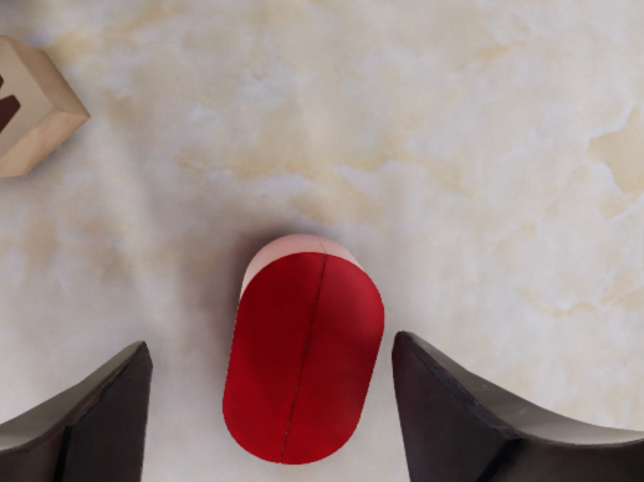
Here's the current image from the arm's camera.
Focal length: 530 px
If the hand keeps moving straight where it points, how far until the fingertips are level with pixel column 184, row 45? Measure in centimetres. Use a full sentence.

For the fingertips to be even with pixel column 184, row 45, the arm must advance 7.3 centimetres.

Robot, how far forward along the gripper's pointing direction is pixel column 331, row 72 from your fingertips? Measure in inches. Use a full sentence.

Measured along the approach axis, the fingertips are short of pixel column 331, row 72 by 2.6 inches.

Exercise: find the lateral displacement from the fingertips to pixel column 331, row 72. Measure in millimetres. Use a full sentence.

To line the gripper up with pixel column 331, row 72, it needs to move 19 millimetres right.

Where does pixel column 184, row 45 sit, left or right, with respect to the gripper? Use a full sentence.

To reach pixel column 184, row 45, the hand has to go left.

